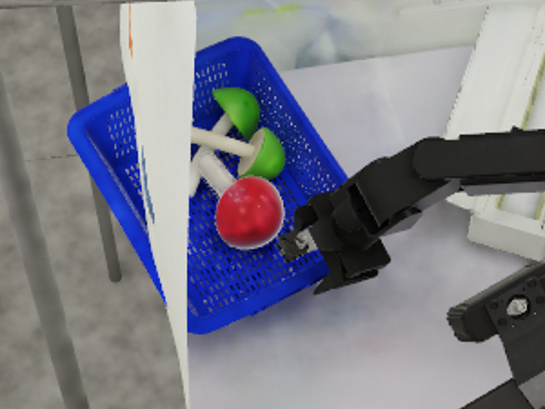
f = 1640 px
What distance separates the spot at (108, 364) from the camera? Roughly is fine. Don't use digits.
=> two hundred seventy-seven centimetres
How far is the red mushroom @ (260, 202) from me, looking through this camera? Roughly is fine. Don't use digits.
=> one hundred ninety-seven centimetres
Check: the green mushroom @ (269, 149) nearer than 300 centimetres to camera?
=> yep
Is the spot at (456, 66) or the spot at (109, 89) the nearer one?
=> the spot at (456, 66)
